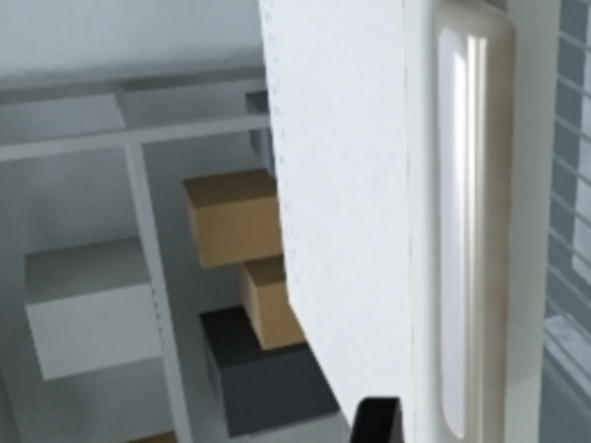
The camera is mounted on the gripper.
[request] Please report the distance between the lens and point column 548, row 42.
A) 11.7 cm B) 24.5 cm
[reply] B
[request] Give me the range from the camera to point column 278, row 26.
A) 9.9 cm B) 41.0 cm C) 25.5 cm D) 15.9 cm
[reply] B
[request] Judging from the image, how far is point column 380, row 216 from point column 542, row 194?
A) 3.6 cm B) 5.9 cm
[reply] B
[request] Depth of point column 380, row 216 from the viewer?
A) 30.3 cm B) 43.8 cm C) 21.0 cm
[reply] A
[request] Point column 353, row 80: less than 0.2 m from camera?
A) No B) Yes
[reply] A
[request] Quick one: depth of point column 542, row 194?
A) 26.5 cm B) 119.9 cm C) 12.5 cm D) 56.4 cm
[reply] A
